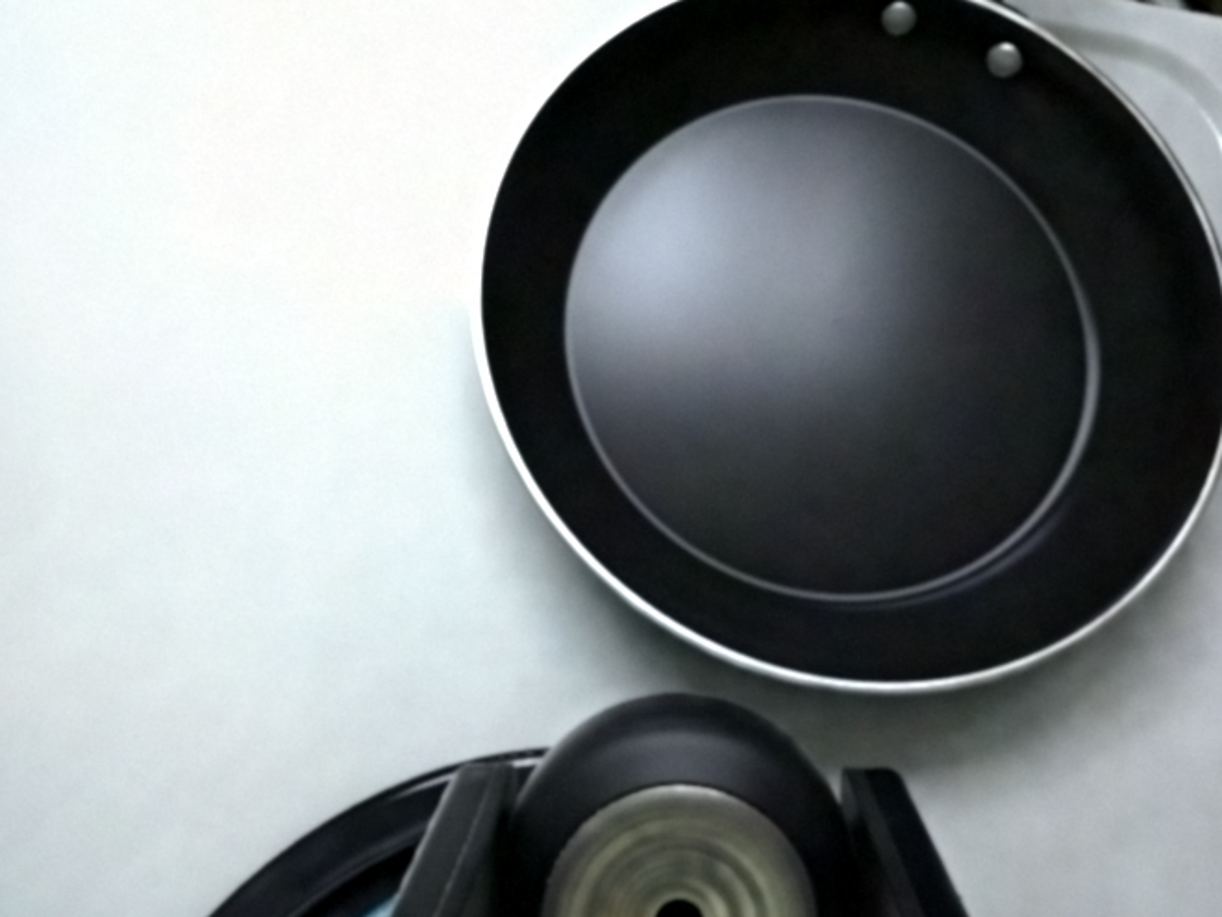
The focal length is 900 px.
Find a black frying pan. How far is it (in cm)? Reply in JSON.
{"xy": [824, 425], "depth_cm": 26.4}
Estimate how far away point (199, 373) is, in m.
0.273
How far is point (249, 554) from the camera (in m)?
0.257
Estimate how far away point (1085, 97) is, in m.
0.271
